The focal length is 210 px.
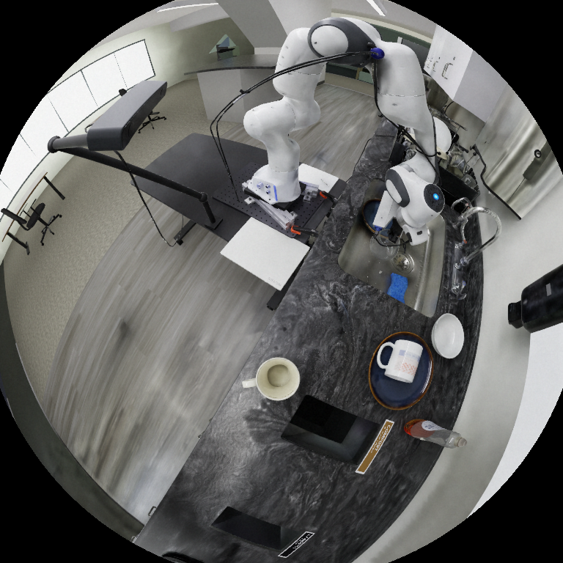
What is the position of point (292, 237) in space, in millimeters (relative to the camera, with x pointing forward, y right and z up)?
(780, 43, 169)

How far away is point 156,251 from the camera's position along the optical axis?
1.630 metres

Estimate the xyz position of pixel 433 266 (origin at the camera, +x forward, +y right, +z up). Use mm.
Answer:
(702, 634, 63)

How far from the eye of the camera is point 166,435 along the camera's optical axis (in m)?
1.073

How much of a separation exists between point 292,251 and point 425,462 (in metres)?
0.845

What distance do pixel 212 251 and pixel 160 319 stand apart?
0.698 metres

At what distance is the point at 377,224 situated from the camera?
1.845 feet

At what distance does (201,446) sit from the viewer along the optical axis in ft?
1.366

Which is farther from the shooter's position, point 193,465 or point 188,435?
point 188,435

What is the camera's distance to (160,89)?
159mm

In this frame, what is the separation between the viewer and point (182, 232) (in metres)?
1.571

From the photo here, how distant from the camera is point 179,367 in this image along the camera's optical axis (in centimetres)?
127.8

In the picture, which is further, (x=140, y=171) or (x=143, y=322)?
(x=143, y=322)

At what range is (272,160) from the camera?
61.0 cm

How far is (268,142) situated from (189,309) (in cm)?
128.8

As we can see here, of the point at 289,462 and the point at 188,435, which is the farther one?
the point at 188,435

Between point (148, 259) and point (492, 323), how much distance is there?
2228mm
